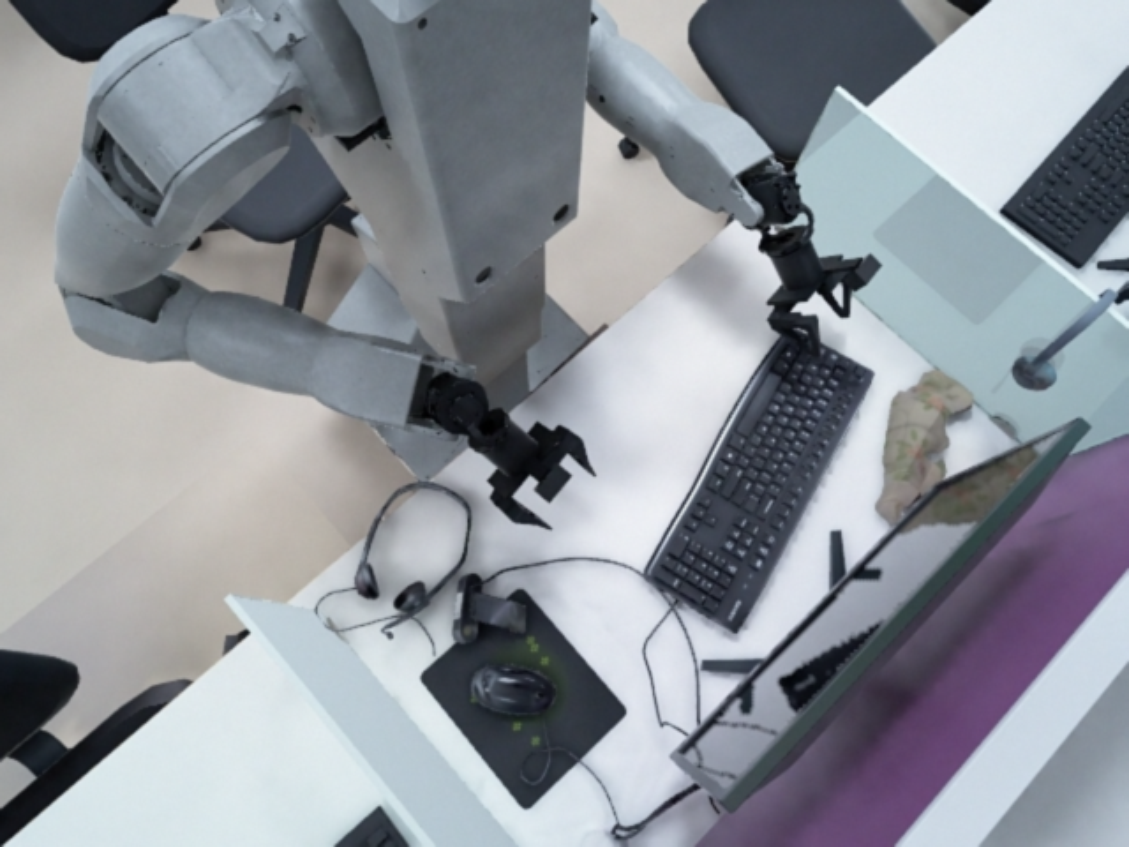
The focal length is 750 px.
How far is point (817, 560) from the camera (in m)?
1.060
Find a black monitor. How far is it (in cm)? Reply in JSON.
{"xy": [919, 546], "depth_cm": 80.8}
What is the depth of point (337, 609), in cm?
102.8
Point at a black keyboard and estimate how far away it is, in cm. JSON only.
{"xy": [727, 567], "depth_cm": 103.2}
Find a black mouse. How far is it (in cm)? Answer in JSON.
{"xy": [494, 689], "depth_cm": 96.8}
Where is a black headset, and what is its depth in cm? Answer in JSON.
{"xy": [418, 600], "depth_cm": 99.6}
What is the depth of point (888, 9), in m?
1.680
